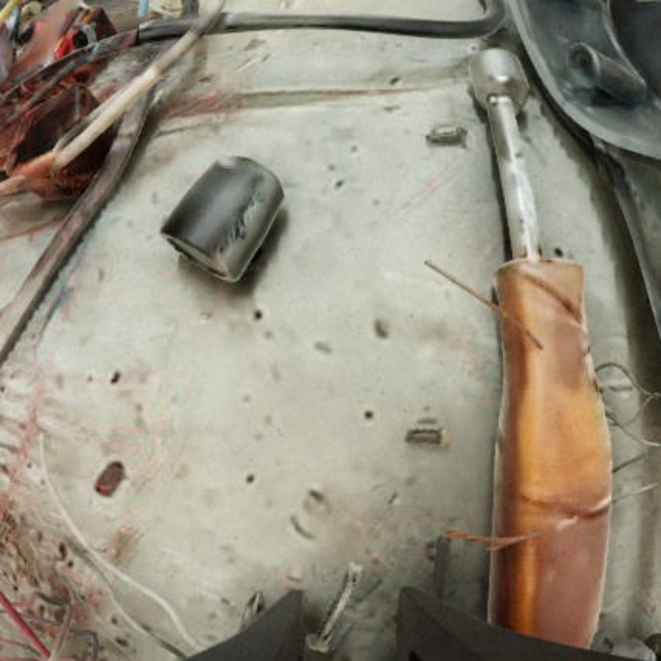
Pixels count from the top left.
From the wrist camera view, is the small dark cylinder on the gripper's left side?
yes
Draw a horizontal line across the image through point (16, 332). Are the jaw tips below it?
Yes.
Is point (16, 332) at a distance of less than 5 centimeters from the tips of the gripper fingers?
no
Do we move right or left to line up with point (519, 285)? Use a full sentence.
Relative to the end effector, point (519, 285) falls on the right.
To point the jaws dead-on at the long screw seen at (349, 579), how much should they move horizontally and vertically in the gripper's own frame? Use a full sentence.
The planar move that aligns the end effector with the long screw seen at (349, 579) is 0.0 centimeters to the left and 0.4 centimeters up.
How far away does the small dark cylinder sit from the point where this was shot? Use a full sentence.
Along the camera's viewing axis, the small dark cylinder is 9.2 centimeters out.
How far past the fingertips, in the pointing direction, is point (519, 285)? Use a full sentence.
Projected onto the approach axis, the distance from the fingertips to point (519, 285) comes to 0.7 centimeters.
